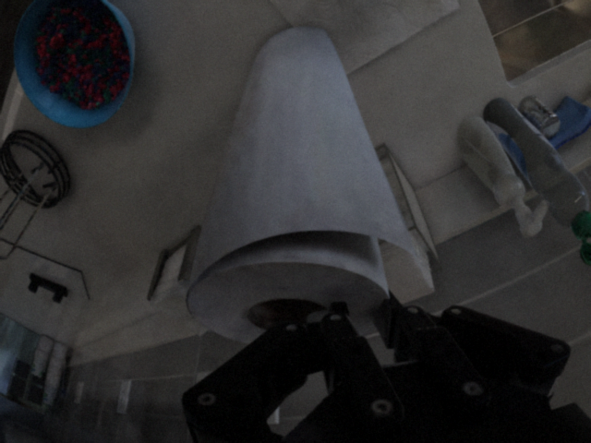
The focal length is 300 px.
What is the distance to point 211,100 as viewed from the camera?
35.6 cm

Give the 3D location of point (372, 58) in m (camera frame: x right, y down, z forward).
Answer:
(0.090, -0.189, 0.311)

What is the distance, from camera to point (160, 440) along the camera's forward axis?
1.738 feet

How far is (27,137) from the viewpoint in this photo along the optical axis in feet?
1.195

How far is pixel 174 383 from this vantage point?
61.3 centimetres

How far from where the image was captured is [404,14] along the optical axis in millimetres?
270

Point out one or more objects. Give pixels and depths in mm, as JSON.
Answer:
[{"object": "paper towel holder", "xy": [49, 204], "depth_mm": 444}, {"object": "blue bowl", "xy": [30, 20], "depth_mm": 196}, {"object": "white paper towel roll", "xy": [301, 226], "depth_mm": 110}, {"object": "green capped dish soap bottle", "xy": [518, 138], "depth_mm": 283}]

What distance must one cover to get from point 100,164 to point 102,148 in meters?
0.037

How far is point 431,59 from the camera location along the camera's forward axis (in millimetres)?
309

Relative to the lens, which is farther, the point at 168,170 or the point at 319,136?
the point at 168,170

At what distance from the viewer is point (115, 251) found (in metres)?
0.596

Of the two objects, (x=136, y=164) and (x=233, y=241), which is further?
(x=136, y=164)

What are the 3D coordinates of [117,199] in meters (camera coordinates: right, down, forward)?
(-0.318, -0.039, 0.481)

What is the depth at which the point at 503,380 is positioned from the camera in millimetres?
88

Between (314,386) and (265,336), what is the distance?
1.195 feet

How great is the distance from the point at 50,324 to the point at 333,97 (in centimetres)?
156.9

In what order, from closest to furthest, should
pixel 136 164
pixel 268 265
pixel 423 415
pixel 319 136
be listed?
pixel 423 415
pixel 268 265
pixel 319 136
pixel 136 164

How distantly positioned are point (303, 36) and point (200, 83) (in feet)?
0.493
